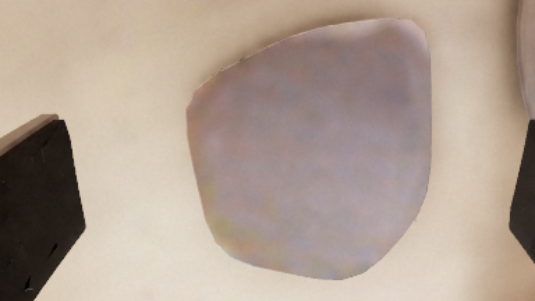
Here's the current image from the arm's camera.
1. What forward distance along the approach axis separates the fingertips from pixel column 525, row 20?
1.7 inches.
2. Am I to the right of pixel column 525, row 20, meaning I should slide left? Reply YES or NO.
NO.
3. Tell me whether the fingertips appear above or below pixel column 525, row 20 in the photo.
Below.
